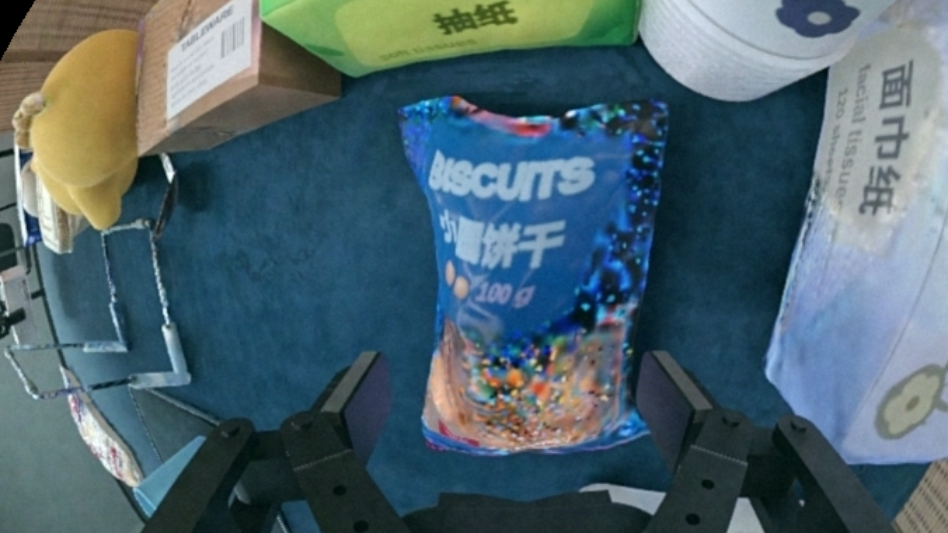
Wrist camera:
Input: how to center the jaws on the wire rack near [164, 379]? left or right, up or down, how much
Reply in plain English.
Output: Jog 301 mm left and 77 mm down.
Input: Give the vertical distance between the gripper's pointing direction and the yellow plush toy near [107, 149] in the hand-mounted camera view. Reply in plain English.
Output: Nudge it 109 mm up.
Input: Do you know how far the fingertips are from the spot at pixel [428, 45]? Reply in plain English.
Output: Approximately 130 mm.
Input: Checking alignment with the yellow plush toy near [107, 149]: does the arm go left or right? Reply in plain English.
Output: Left, no doubt.
